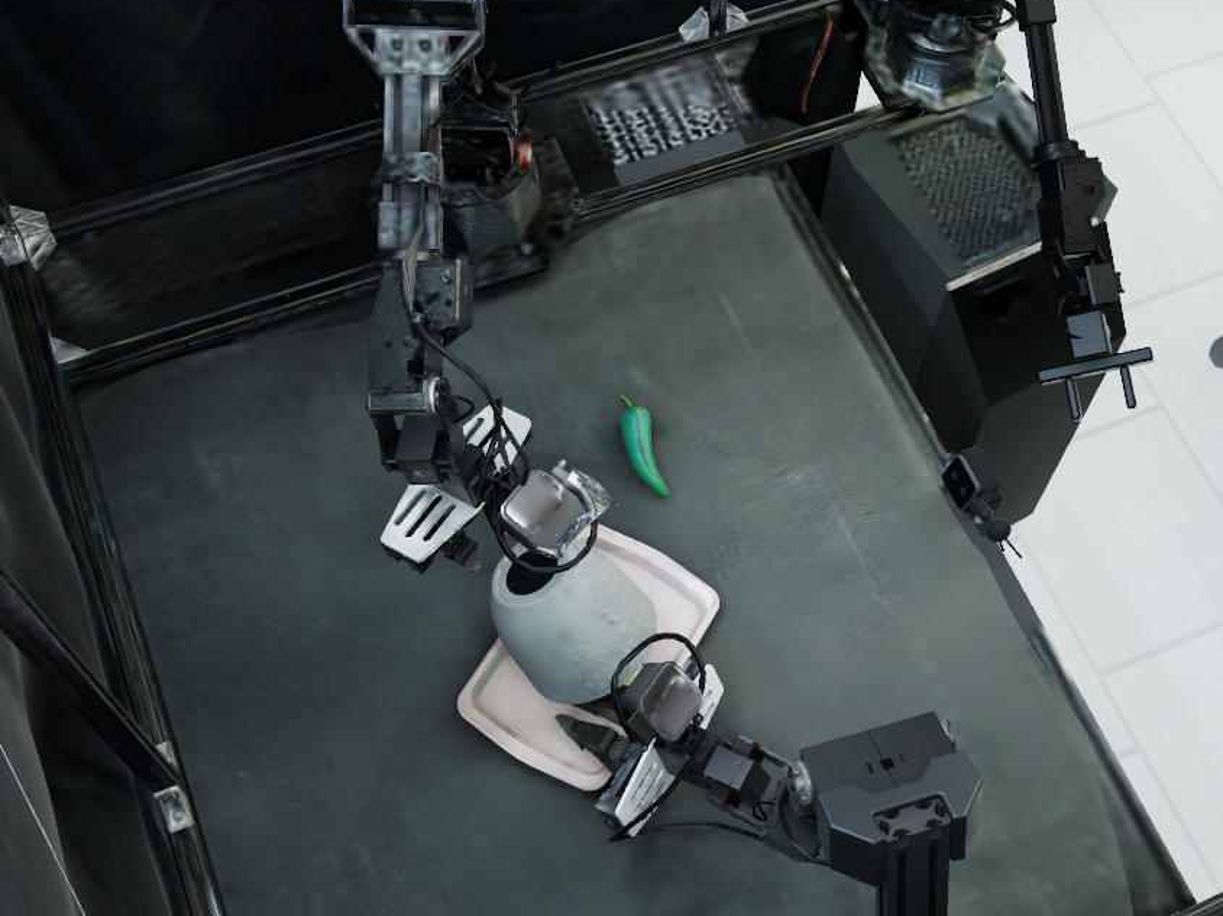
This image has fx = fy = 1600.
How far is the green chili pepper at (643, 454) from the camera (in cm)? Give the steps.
True size: about 8.7 cm
Edges: (630, 403), (652, 489)
Size in pixels = sqrt((652 - 630)^2 + (489 - 403)^2) = 89 px
Depth = focal length * true size / size in pixels = 1600 * 8.7 / 89 = 156.4 cm
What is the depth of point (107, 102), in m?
1.516
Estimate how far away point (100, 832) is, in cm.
121.1
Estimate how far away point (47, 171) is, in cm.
155.2
